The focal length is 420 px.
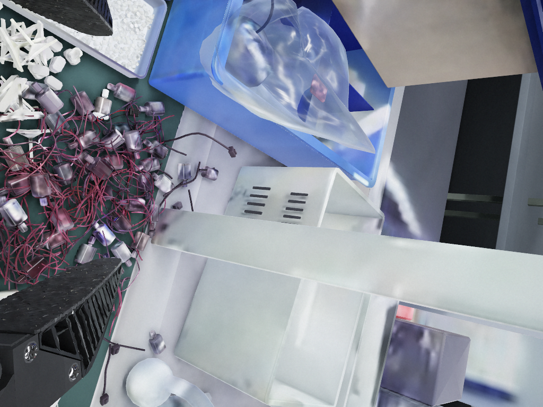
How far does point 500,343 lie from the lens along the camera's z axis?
4.525 feet

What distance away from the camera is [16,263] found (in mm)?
365

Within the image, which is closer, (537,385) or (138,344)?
(138,344)

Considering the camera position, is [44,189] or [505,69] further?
[505,69]

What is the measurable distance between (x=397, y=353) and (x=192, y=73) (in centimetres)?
67.7

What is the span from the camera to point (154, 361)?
1.528 ft

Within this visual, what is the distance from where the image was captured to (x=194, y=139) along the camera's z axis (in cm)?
52.0

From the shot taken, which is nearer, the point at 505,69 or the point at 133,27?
the point at 133,27

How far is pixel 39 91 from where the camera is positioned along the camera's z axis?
363 millimetres

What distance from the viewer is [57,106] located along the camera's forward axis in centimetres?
37.4

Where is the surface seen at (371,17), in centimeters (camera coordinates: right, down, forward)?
(12.2, -22.6, 51.3)

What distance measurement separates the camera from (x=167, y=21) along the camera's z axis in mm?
474

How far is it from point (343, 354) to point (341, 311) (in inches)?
2.21

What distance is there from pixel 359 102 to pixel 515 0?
0.25 m

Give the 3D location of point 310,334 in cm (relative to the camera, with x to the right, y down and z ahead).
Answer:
(5.4, 18.2, 58.6)

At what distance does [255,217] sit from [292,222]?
0.194 feet

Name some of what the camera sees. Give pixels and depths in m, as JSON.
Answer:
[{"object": "clear bag", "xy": [262, 47], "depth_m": 0.382}, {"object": "motor", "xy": [183, 167], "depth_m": 0.497}]

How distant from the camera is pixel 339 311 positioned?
0.57 m
